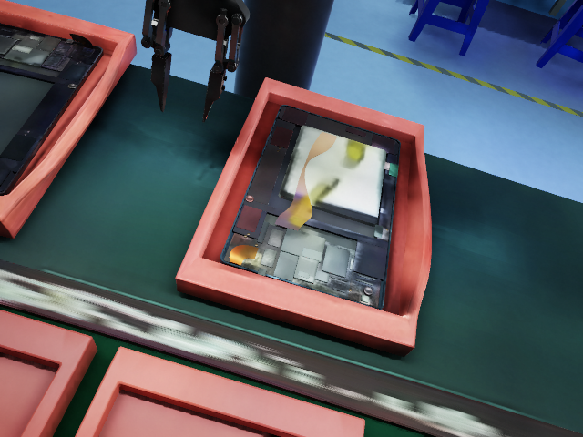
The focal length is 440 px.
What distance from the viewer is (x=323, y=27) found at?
0.650 metres

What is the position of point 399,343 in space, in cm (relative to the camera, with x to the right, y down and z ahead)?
(9.9, 11.5, 40.5)

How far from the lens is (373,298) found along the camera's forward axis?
0.439 m

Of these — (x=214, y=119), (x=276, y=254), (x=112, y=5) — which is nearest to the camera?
(x=276, y=254)

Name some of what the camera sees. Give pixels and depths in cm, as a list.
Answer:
- red tray [327, 315]: 40.6 cm

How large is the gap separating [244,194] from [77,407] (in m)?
0.256

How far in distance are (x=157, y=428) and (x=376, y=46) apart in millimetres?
2161

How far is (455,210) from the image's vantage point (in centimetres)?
56.0

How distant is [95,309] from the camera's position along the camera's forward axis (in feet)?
1.293

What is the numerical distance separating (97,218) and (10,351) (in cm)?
15.2

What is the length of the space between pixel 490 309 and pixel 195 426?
32.7 centimetres

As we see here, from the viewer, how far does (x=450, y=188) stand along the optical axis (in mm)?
583

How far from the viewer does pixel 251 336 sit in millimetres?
408

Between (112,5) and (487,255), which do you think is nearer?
(487,255)

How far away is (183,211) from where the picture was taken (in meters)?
0.479

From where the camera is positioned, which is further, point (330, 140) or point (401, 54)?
point (401, 54)

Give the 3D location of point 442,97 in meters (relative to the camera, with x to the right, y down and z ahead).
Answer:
(0.693, -0.554, 2.024)

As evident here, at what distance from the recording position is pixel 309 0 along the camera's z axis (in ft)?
1.934
